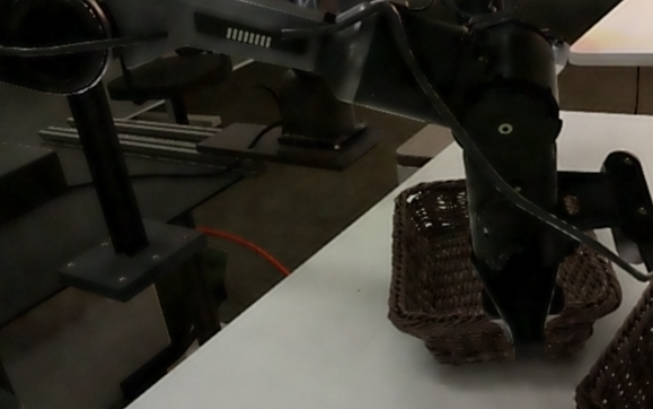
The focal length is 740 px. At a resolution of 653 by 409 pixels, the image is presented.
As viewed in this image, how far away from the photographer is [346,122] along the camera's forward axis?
994mm

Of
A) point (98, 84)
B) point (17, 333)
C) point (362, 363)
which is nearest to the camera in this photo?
point (362, 363)

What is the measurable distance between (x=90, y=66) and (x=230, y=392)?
384mm

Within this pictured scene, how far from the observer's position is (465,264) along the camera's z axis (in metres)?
0.796

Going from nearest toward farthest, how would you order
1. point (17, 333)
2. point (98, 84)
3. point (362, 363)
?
point (362, 363)
point (98, 84)
point (17, 333)

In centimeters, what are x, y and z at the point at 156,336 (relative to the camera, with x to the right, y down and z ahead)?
(-27.2, 21.0, 116.5)

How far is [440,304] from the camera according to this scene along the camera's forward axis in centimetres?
73.5

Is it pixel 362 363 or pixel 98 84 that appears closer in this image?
pixel 362 363

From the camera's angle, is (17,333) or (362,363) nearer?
(362,363)

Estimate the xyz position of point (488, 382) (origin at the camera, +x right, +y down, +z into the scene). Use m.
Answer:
(0.140, 0.154, 0.645)

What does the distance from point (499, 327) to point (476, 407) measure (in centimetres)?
7.0

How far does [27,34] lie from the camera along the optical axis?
387 mm

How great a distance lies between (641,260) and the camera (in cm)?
49.2

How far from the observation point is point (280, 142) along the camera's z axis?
103.7 cm

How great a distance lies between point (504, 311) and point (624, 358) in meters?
0.127

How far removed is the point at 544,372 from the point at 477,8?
41.4 cm

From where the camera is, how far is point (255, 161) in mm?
1073

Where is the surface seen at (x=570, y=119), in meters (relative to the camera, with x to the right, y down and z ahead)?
(0.379, -0.132, 1.174)

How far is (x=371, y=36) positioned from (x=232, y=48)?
0.077 m

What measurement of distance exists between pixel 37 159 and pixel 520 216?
829 millimetres

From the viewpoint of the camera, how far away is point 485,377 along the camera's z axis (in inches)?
25.63

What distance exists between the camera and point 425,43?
0.404 metres
